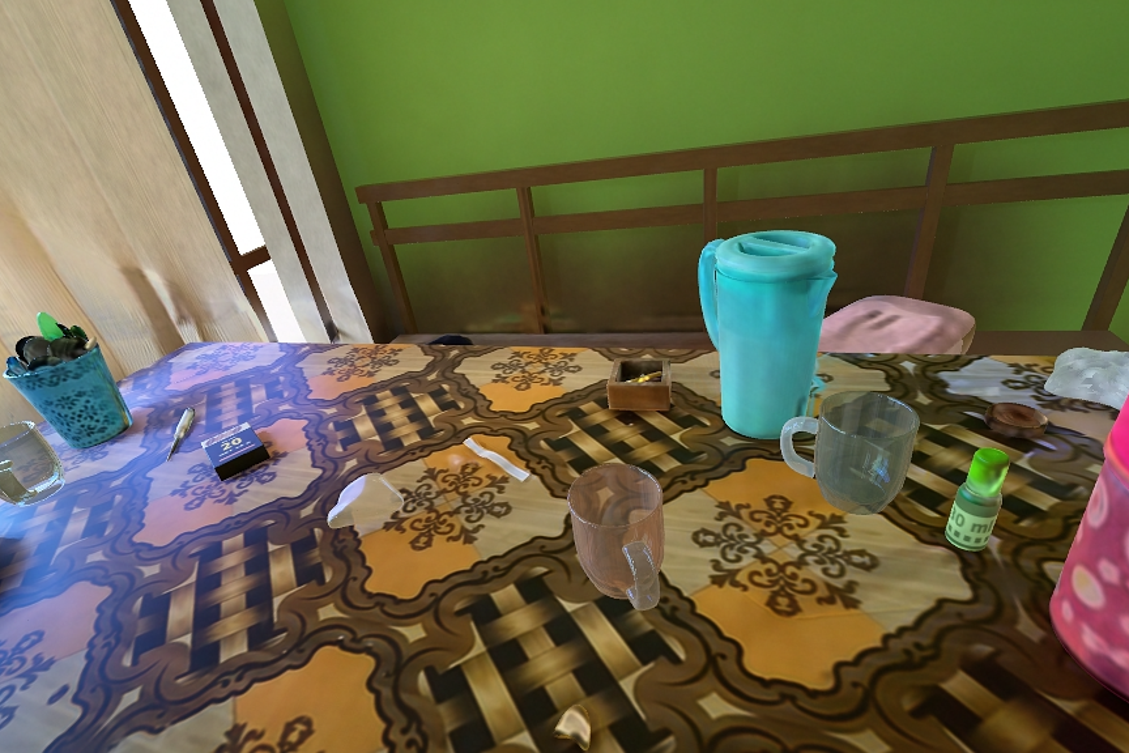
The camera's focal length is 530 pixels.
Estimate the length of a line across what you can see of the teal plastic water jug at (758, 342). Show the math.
True size ≈ 12.8 cm
Edge pixels: (708, 333), (816, 353)
Size in the image = √((816 − 708)² + (353 − 333)²) = 110 px
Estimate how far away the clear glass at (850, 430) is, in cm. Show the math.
True size ≈ 10.8 cm
Edge pixels: (827, 501), (864, 390)
Size in the image = √((864 − 827)² + (501 − 390)²) = 117 px
Distance from the camera = focal length × true size ÷ size in the image = 530 × 10.8 ÷ 117 = 48.9 cm
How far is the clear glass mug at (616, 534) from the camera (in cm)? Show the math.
True size ≈ 10.9 cm
Edge pixels: (612, 464), (621, 598)
Size in the image = √((621 − 612)² + (598 − 464)²) = 134 px
Distance from the camera = focal length × true size ÷ size in the image = 530 × 10.9 ÷ 134 = 43.1 cm
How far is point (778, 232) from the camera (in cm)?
56.3
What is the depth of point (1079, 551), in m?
0.343
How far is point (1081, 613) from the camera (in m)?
0.343
